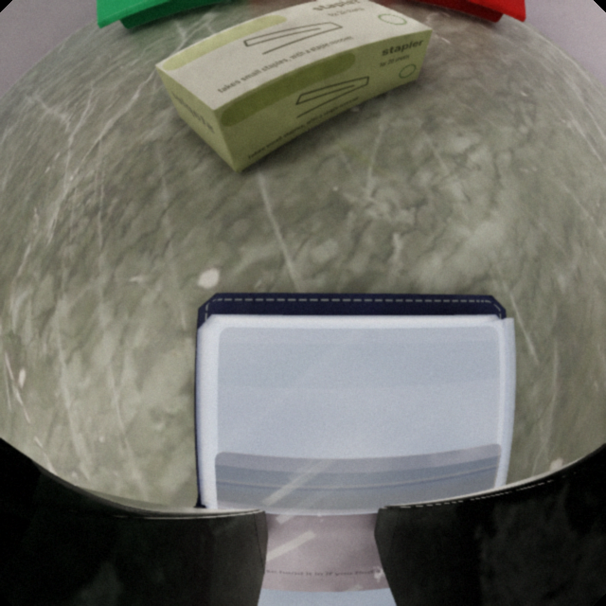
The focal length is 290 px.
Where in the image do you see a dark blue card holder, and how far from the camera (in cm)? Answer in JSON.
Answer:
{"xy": [352, 429], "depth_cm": 7.0}

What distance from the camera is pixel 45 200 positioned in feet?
0.36

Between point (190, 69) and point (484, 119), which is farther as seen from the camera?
point (484, 119)

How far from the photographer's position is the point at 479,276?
3.63 inches

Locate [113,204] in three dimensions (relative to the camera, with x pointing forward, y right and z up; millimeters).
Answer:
(104, -84, 44)

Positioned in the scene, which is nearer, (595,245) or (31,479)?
(31,479)

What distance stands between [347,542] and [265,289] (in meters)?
0.08

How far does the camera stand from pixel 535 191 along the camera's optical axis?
100 mm

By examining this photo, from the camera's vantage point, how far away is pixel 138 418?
0.09m

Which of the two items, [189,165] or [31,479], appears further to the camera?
[189,165]

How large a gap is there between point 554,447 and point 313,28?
0.20 metres

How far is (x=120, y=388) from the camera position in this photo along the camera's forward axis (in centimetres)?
8.8

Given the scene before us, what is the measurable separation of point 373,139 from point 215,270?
0.08 metres

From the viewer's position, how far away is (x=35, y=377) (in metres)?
0.09

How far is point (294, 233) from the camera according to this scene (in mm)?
97

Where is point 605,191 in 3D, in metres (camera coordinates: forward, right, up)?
(0.101, 0.192, 0.071)

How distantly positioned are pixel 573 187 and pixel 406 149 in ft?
0.35

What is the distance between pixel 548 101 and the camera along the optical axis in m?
0.12
